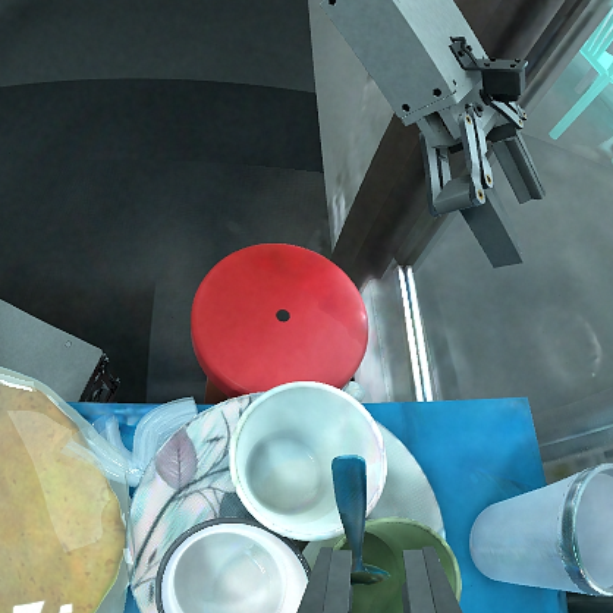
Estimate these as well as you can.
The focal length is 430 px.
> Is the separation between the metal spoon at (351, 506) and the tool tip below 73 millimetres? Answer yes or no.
Yes
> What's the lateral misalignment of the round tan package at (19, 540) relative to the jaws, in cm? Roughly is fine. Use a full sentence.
Lining my fingers up with the round tan package at (19, 540) takes a sideways move of 23 centimetres to the left.
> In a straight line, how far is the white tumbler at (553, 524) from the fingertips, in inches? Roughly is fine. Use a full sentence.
The distance separating the white tumbler at (553, 524) from the fingertips is 5 inches.
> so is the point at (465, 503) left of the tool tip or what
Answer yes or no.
No
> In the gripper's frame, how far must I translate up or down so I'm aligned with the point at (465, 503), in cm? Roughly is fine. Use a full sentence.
The TCP, moving up or down in the gripper's frame to center on the point at (465, 503), needs to go 6 centimetres down.
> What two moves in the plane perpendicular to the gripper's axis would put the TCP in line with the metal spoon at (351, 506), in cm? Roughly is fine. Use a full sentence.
In gripper coordinates, pointing the fingers straight at the metal spoon at (351, 506) calls for a shift of 1 centimetre to the left and 2 centimetres up.
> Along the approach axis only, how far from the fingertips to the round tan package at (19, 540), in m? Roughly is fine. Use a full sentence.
The along-axis distance from the fingertips to the round tan package at (19, 540) works out to 0.04 metres.
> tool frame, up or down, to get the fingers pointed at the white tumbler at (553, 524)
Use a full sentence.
In the gripper frame, the vertical direction toward the white tumbler at (553, 524) is down.
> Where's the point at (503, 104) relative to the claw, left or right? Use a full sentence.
To reach the point at (503, 104), the hand has to go right.
